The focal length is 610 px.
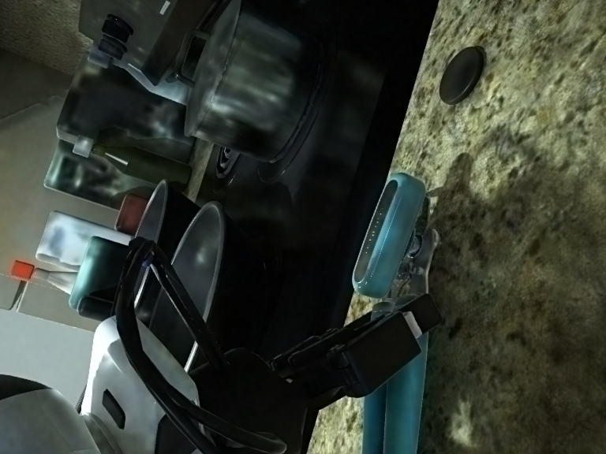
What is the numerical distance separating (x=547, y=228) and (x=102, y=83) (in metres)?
1.377

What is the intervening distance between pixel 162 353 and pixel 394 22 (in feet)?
1.526

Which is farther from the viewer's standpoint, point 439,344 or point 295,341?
point 295,341

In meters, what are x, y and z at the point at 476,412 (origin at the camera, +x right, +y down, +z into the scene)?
(0.102, 0.109, 0.358)

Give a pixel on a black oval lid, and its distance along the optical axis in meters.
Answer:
[471,65], 0.475 meters

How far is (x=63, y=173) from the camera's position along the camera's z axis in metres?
1.690

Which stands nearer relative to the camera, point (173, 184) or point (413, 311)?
point (413, 311)

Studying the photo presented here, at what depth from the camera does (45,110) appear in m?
1.832

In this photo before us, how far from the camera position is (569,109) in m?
0.370

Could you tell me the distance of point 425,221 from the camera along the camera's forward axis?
433mm

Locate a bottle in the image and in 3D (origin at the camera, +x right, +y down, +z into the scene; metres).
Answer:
[17,269], at (-0.645, 0.097, 1.376)

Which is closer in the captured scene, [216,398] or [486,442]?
[216,398]

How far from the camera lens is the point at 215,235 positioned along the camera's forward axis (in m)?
0.805

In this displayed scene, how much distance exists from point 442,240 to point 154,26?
0.727 m

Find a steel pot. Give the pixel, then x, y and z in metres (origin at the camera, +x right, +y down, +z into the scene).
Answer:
[251, 84], at (-0.063, -0.173, 0.739)

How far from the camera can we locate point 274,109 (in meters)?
0.758

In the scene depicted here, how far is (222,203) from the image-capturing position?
1053 millimetres

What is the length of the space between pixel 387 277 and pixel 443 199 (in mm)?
87

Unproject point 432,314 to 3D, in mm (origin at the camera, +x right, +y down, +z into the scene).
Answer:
(85, 57, 398)

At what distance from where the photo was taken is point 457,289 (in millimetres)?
412
